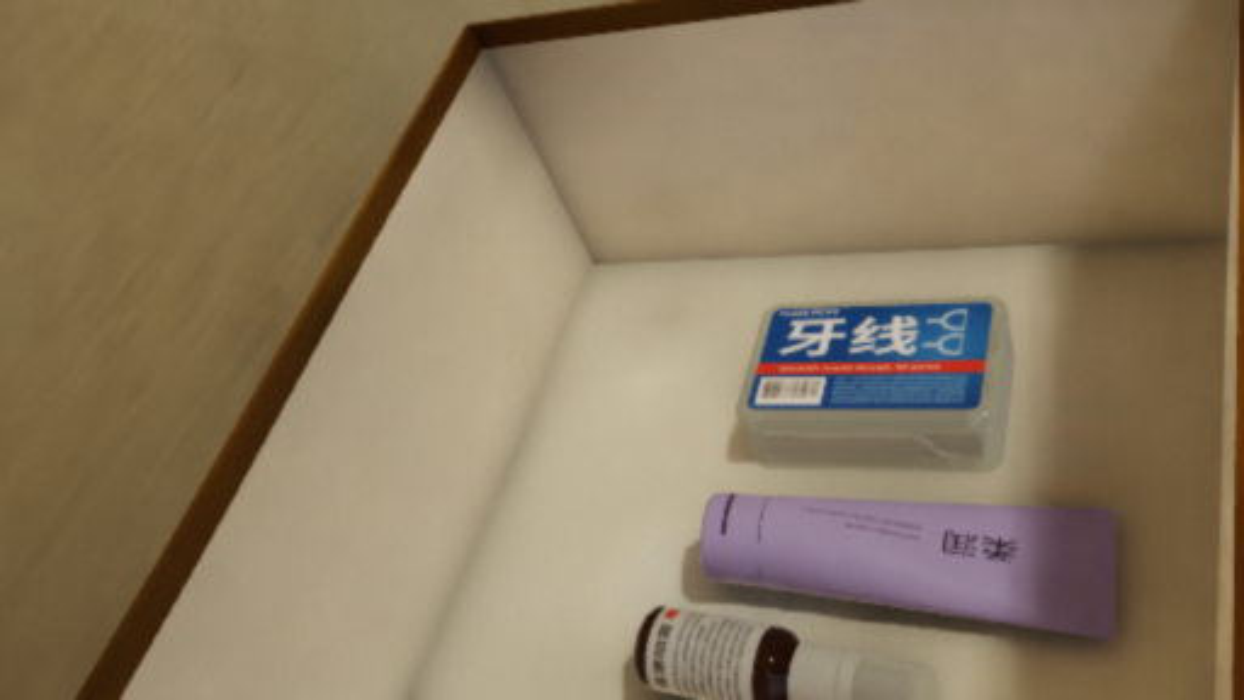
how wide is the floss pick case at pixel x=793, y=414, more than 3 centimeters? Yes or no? Yes.
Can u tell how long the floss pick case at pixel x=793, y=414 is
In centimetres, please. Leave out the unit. 8.7
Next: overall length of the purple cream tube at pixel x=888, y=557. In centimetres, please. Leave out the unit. 12.1
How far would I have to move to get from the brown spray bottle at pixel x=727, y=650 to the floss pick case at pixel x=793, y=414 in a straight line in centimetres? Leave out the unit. 8.7
